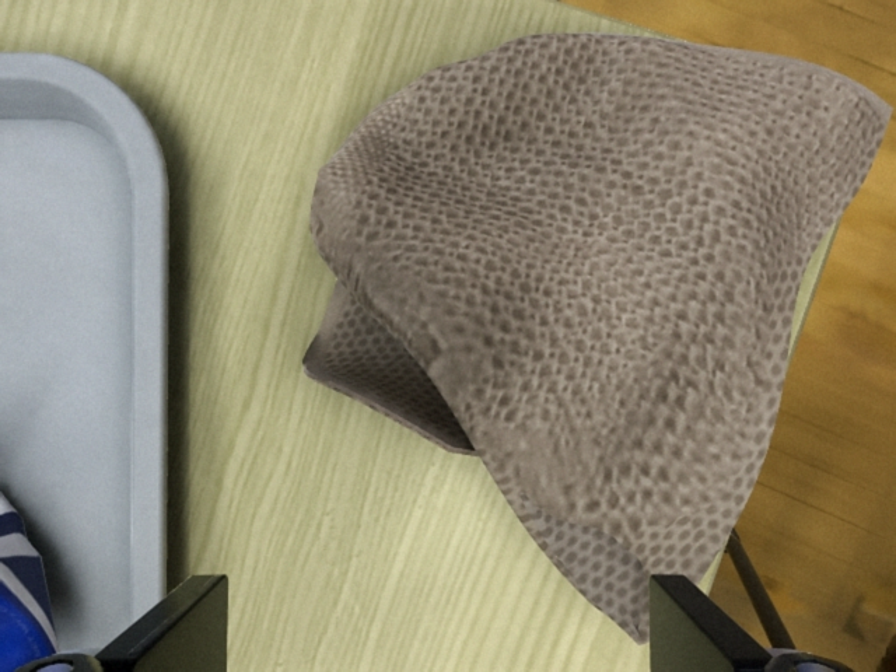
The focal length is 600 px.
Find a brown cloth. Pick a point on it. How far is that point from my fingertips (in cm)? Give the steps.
Where the fingertips would meet: pixel (439, 598), depth ≈ 13.4 cm
Brown cloth: pixel (623, 282), depth ≈ 18.1 cm
Ahead = object depth - fingertip depth = 18.1 - 13.4 = 4.7 cm
Right of the fingertips ≈ 5.5 cm
Down from the fingertips ≈ -7.5 cm
Total distance = √(ahead² + right² + down²) = √(4.7² + 5.5² + (-7.5)²) = 10.4 cm
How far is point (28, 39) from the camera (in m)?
0.229
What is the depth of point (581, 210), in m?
0.190
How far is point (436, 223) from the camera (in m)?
0.181
